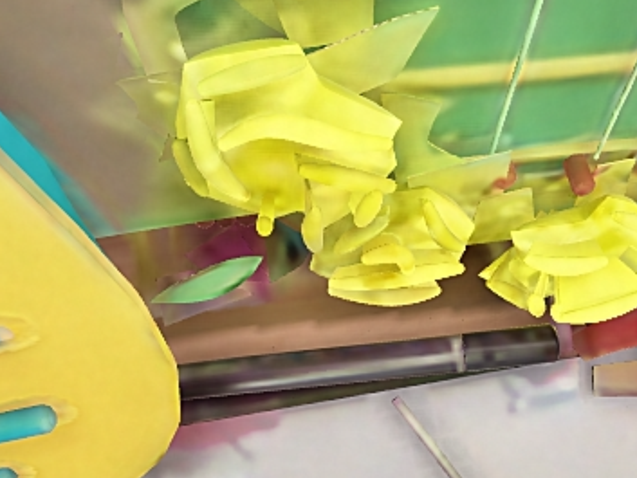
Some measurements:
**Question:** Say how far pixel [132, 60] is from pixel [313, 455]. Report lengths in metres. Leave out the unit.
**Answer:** 0.138

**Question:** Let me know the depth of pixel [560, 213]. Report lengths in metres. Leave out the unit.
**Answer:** 0.189

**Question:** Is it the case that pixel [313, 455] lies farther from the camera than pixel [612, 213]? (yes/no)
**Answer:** yes

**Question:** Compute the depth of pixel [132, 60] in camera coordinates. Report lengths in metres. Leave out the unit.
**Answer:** 0.137

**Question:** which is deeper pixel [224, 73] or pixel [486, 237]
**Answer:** pixel [486, 237]

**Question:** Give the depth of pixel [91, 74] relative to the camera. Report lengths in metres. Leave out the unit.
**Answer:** 0.136

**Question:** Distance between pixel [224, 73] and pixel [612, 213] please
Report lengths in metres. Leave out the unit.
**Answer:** 0.111

